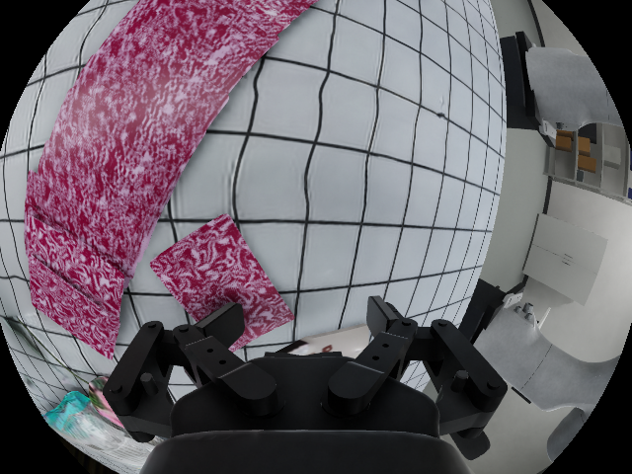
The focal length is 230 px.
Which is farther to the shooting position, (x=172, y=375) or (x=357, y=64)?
(x=172, y=375)

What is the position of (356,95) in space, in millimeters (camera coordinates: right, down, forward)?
(25, -88, 119)

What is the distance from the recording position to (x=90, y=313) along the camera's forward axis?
0.092 meters

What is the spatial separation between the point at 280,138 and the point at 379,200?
78 millimetres

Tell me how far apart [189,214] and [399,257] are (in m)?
0.154

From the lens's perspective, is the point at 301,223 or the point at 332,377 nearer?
the point at 332,377

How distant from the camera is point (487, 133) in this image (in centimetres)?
17.5

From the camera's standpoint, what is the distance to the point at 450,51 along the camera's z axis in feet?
0.425

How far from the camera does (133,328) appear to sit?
11.3cm

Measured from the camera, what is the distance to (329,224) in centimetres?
14.1

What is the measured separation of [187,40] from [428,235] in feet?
0.724

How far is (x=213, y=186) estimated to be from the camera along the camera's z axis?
0.109m

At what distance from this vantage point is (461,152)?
16.6 cm

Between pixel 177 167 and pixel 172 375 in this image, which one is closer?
pixel 177 167

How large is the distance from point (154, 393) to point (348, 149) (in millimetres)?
154

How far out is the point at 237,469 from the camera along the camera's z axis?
0.051 ft

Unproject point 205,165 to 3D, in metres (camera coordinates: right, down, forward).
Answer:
(-0.058, -0.037, 0.104)
